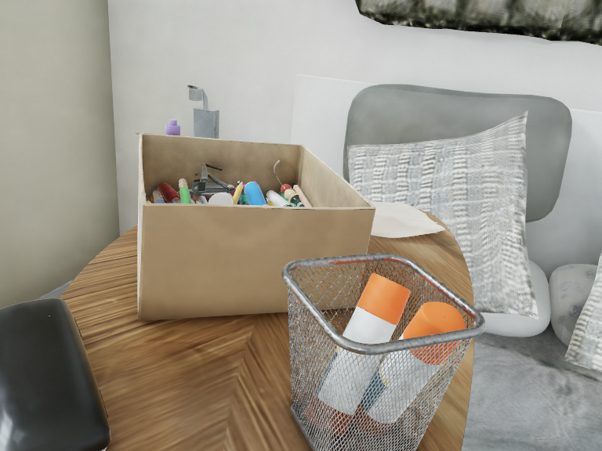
The glasses located at (202, 186) appears at a camera distance of 0.5 m.
Seen from the camera, the mesh basket located at (316, 441) lies at a depth of 0.3 m.
Relative to the camera, point (144, 3) sits at a depth of 2.0 m.
Of point (305, 110) and point (38, 287), the camera is farther from point (38, 287).
Measured from the camera, point (588, 284) is 1.4 m away.
